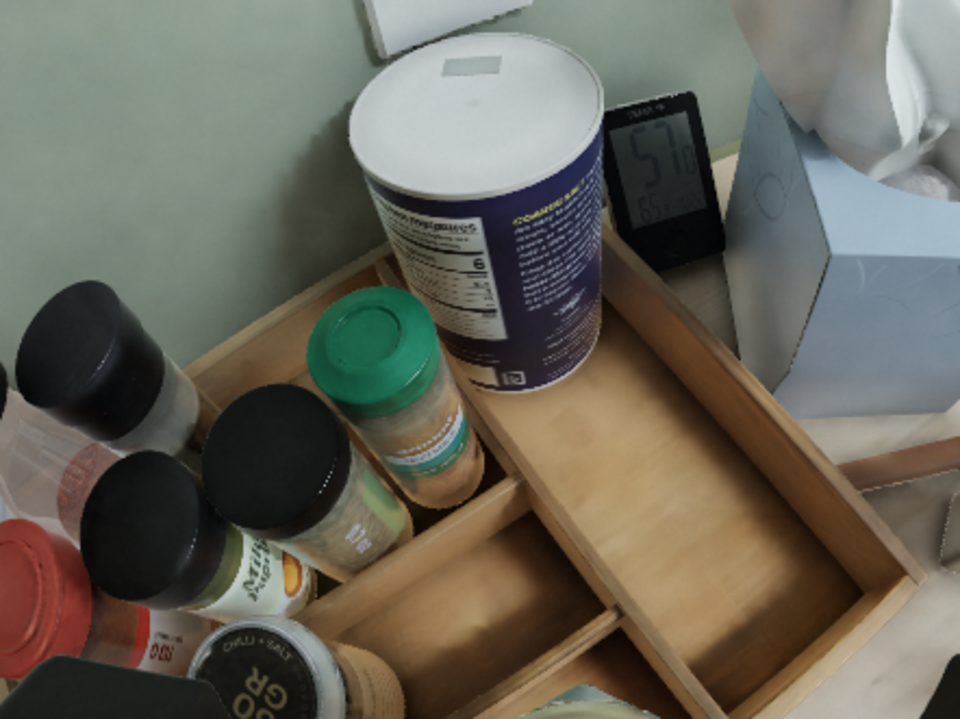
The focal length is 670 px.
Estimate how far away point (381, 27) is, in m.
0.222
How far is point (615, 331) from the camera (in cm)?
33.1
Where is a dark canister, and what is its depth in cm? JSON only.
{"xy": [502, 274], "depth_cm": 23.1}
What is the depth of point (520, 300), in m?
0.247
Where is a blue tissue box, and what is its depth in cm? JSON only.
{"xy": [824, 259], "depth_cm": 20.5}
